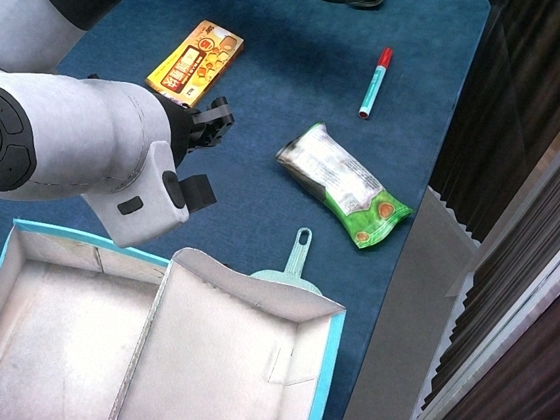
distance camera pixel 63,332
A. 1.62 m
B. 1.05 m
B

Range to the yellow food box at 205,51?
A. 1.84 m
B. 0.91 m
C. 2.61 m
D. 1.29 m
D

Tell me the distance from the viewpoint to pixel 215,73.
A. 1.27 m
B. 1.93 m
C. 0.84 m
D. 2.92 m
A

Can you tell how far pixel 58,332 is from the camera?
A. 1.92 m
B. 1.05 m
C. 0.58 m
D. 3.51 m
B

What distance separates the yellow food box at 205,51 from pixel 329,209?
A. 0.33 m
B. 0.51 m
A

